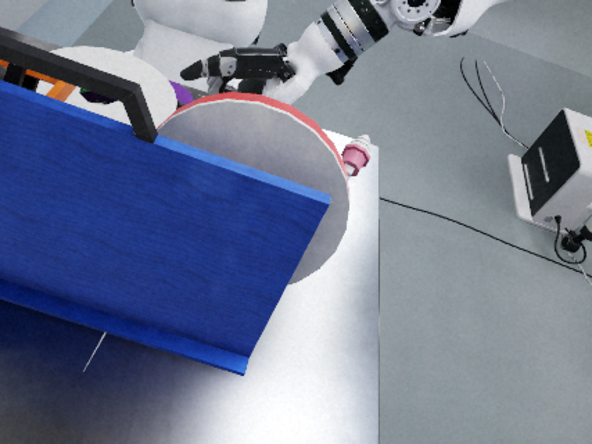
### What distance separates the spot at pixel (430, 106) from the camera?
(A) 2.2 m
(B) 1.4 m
(A)

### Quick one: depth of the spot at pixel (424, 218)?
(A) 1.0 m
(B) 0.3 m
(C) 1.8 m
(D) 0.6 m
(C)

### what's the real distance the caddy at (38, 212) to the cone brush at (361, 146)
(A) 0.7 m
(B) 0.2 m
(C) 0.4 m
(C)

